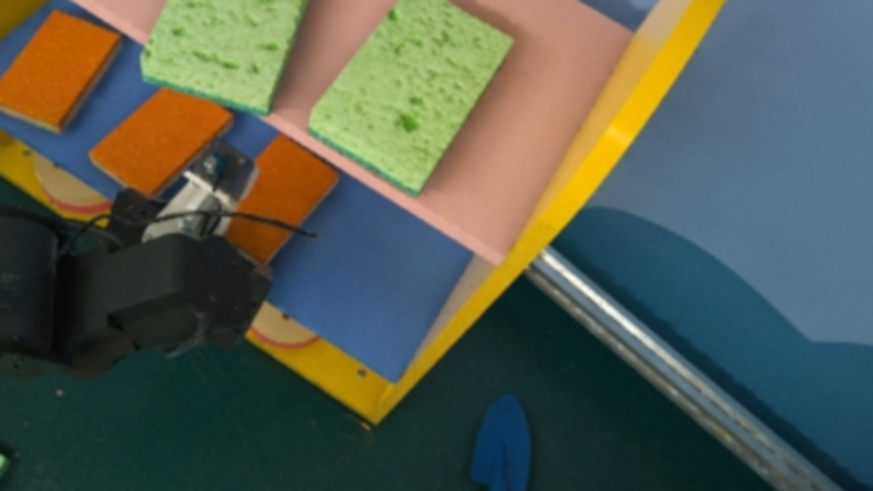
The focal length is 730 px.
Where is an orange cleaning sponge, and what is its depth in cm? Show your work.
Pixel: (71, 56)
Endpoints: (25, 49), (90, 94)
Size in pixels = sqrt((90 - 25)^2 + (94 - 49)^2) = 79 px
True size ≈ 7.2 cm
Distance from the camera = focal length * true size / size in pixels = 730 * 7.2 / 79 = 66.5 cm
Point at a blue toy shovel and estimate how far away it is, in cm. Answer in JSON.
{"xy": [502, 456], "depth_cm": 73.2}
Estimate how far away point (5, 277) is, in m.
0.380
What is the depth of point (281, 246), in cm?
64.1
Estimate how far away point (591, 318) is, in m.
0.731
